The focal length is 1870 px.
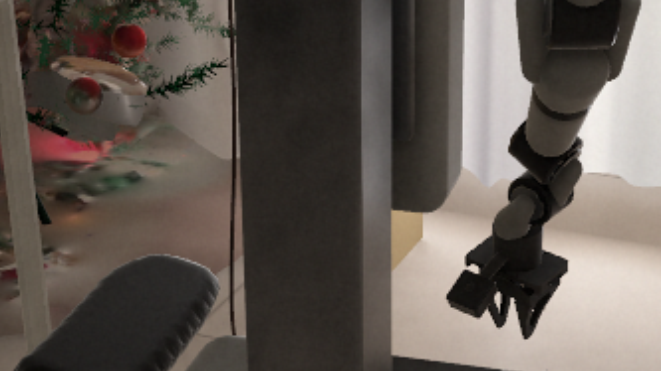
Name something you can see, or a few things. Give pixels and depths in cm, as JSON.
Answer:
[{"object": "office chair", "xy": [126, 340], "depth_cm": 101.0}]

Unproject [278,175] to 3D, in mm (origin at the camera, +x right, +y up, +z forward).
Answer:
(-41, 8, 1494)

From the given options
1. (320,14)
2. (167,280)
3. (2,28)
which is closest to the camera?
(167,280)

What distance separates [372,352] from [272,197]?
167 millimetres

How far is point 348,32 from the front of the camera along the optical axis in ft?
4.682

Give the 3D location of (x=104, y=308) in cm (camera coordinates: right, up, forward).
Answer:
(-12.5, -6.8, 104.4)

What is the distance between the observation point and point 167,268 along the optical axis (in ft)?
3.571

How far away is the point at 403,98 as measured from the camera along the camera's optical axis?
1.565 m

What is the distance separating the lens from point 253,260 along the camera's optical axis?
1.532m

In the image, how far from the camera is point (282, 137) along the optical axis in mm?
1479

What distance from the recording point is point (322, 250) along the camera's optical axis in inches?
59.41

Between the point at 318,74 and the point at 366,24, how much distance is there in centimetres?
5.3

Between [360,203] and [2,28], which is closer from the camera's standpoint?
[360,203]

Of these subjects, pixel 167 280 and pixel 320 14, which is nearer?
pixel 167 280

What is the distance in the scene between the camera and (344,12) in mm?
1422

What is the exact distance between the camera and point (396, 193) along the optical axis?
1622 mm

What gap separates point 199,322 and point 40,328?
3.993ft

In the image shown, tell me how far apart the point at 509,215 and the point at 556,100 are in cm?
25.9
